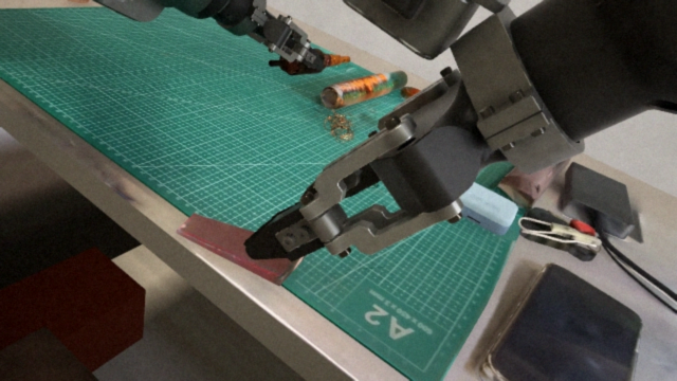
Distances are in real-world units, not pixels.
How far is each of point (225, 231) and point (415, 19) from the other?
20.7 cm

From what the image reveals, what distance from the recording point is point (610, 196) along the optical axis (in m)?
0.511

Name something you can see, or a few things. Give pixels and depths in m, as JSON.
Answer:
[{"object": "black power bank", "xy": [597, 191], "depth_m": 0.512}, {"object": "copper-wound tube", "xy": [340, 94], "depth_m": 0.524}]

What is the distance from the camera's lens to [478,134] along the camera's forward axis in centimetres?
15.1

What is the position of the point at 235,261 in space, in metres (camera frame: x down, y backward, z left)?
(0.046, -0.290, 0.067)

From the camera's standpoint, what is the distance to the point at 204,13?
41.8cm

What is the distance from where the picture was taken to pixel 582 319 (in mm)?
328

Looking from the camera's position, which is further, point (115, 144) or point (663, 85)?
point (115, 144)

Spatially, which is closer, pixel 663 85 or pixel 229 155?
pixel 663 85

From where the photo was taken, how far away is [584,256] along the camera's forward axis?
0.413 metres

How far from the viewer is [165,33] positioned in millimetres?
597

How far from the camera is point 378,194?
1.347ft

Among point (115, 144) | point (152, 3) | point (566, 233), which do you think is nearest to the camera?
point (115, 144)

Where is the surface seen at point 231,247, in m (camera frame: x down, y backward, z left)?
(0.038, -0.296, 0.071)

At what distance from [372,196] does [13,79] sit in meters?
0.339

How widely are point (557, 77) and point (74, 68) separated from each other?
0.464 meters

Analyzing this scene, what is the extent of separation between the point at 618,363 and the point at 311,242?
0.245m

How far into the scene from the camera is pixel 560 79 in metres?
0.137
